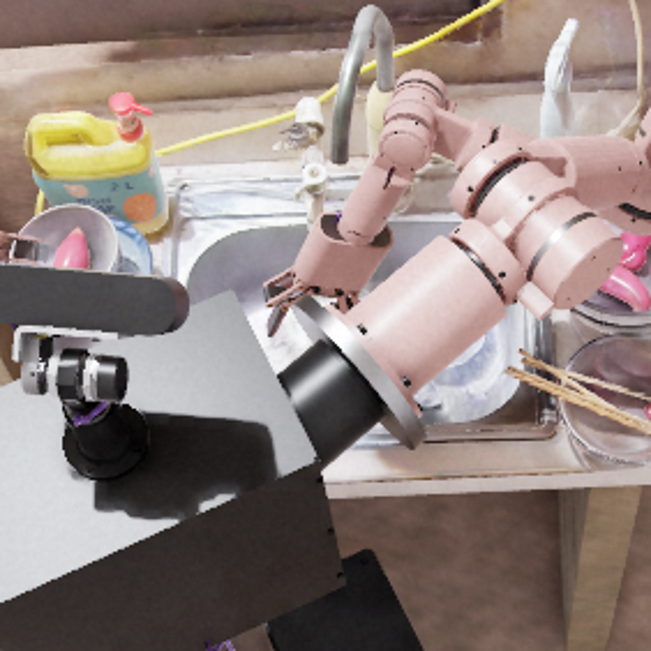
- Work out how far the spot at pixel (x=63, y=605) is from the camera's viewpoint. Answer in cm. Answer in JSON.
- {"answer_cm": 124}
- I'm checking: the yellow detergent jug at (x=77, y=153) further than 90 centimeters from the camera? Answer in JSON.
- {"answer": true}
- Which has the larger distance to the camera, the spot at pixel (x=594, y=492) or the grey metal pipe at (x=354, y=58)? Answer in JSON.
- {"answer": "spot at pixel (x=594, y=492)"}
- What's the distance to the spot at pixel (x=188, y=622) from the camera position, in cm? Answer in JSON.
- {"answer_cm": 138}
